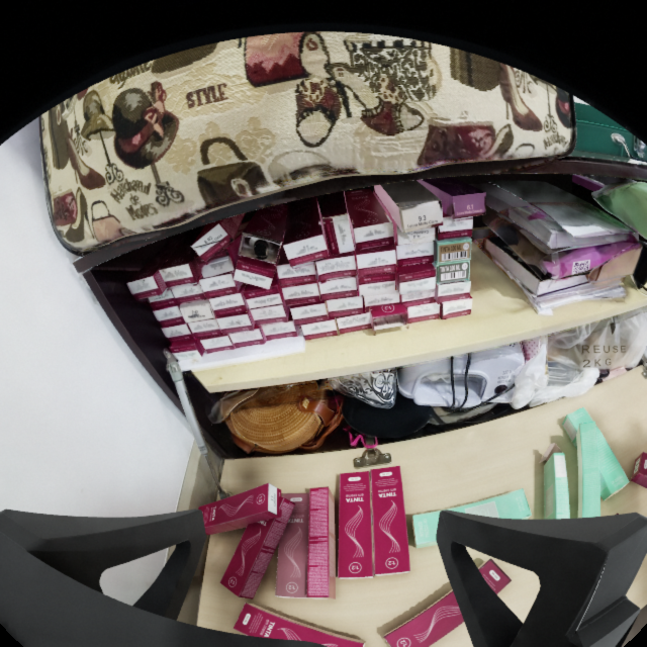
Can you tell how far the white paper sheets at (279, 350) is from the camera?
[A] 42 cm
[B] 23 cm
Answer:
A
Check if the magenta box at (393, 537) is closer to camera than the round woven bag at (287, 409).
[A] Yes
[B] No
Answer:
A
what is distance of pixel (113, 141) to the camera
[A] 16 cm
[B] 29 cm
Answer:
A
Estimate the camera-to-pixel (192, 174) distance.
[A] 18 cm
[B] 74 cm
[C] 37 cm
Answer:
A
